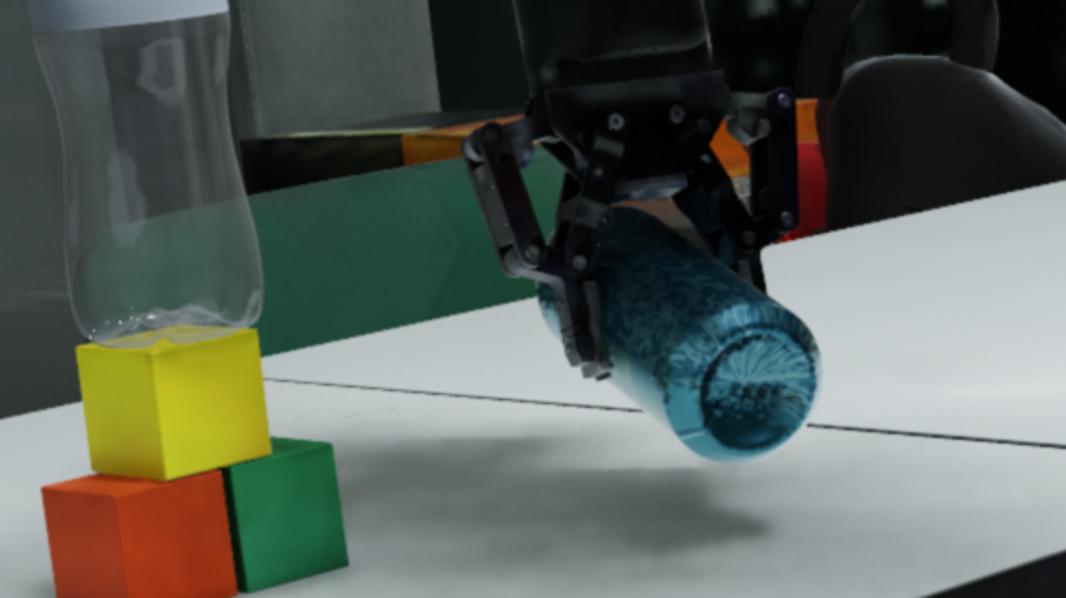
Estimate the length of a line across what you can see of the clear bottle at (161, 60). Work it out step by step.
True span ≈ 6.7 cm
Edge pixels: (44, 76), (229, 51)
Apparent span = √((229 − 44)² + (76 − 51)²) = 187 px
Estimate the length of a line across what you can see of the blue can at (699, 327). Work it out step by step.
True span ≈ 6.4 cm
Edge pixels: (643, 409), (737, 274)
Apparent span = √((737 − 643)² + (409 − 274)²) = 165 px
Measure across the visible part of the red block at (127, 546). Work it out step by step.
True span ≈ 6.8 cm
Edge pixels: (50, 557), (228, 534)
Apparent span = √((228 − 50)² + (557 − 534)²) = 179 px
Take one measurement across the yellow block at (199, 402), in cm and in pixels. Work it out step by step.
True span ≈ 6.9 cm
Edge pixels: (84, 417), (264, 395)
Apparent span = √((264 − 84)² + (417 − 395)²) = 181 px
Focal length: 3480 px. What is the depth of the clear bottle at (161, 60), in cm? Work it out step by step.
Depth = focal length × true span ÷ apparent span = 3480 × 6.7 ÷ 187 = 124.7 cm
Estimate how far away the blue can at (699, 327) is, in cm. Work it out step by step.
Depth = focal length × true span ÷ apparent span = 3480 × 6.4 ÷ 165 = 135.0 cm
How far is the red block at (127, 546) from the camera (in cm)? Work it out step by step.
Depth = focal length × true span ÷ apparent span = 3480 × 6.8 ÷ 179 = 132.2 cm
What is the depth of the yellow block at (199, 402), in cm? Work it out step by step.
Depth = focal length × true span ÷ apparent span = 3480 × 6.9 ÷ 181 = 132.7 cm
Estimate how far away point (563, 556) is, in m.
1.335
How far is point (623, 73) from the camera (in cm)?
137.2
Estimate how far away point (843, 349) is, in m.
1.763
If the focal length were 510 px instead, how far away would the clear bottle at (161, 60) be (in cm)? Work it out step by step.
Depth = focal length × true span ÷ apparent span = 510 × 6.7 ÷ 187 = 18.3 cm
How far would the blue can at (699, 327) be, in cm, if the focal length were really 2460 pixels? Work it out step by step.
Depth = focal length × true span ÷ apparent span = 2460 × 6.4 ÷ 165 = 95.4 cm
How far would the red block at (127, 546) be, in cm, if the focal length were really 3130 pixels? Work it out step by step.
Depth = focal length × true span ÷ apparent span = 3130 × 6.8 ÷ 179 = 118.9 cm
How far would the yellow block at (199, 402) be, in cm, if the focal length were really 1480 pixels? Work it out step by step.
Depth = focal length × true span ÷ apparent span = 1480 × 6.9 ÷ 181 = 56.4 cm
